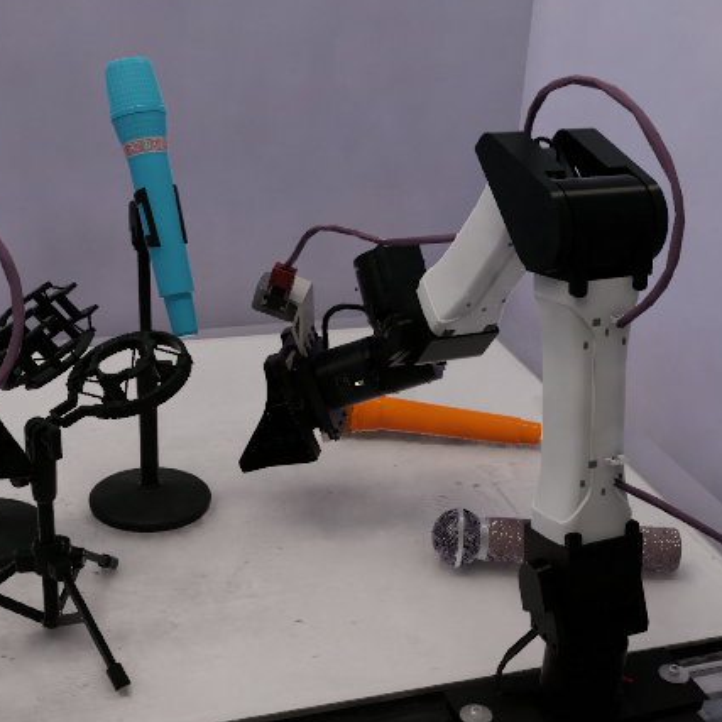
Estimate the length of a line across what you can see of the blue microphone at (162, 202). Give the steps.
Real span ≈ 22.8 cm
Opposite edges: (122, 59), (197, 327)
Apparent span = √((197 − 122)² + (327 − 59)²) = 278 px
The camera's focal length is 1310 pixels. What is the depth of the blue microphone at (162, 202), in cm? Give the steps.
Depth = focal length × real span / apparent span = 1310 × 22.8 / 278 = 107.4 cm
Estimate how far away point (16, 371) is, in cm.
111.0
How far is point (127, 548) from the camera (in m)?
1.195
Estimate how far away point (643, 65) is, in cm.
142.8
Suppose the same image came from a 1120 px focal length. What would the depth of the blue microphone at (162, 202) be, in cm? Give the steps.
Depth = focal length × real span / apparent span = 1120 × 22.8 / 278 = 91.9 cm
